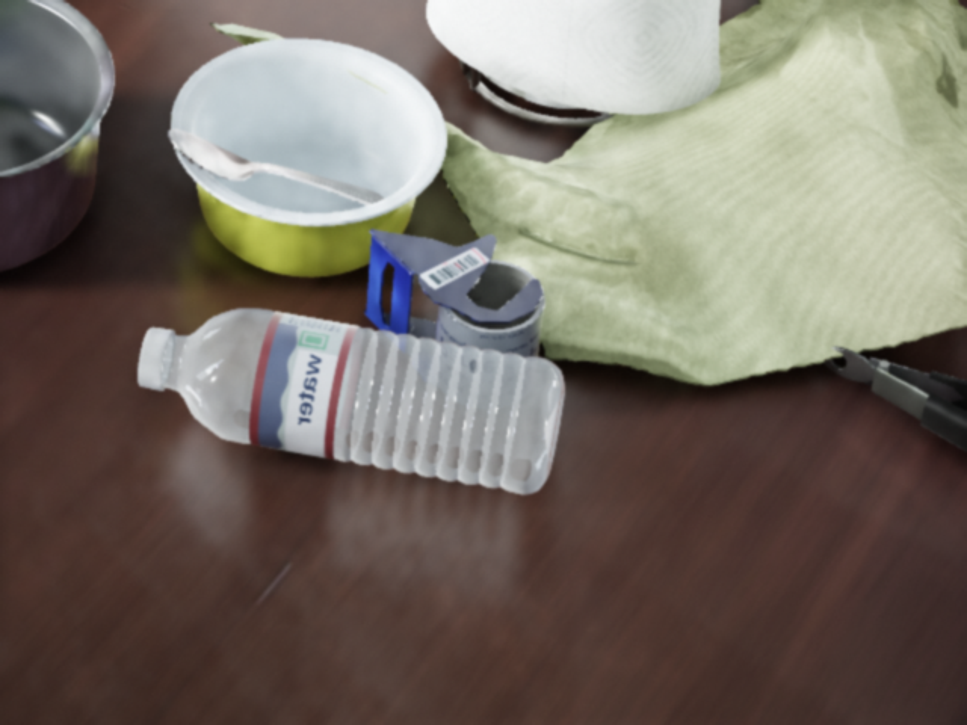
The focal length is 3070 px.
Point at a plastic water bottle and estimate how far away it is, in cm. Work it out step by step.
Position in the image: (381, 425)
Opposite edges: (349, 460), (373, 329)
Span in pixels = √((373 − 349)² + (460 − 329)²) = 133 px
Actual span ≈ 6.2 cm
Distance from the camera = focal length × actual span ÷ span in pixels = 3070 × 6.2 ÷ 133 = 143.1 cm
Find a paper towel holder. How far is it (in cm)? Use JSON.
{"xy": [475, 85], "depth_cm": 163.1}
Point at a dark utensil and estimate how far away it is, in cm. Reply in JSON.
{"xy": [946, 416], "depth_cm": 147.1}
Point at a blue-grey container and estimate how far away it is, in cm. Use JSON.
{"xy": [487, 302], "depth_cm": 148.8}
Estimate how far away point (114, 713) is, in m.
1.33
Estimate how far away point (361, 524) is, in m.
1.42
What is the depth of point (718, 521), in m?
1.44
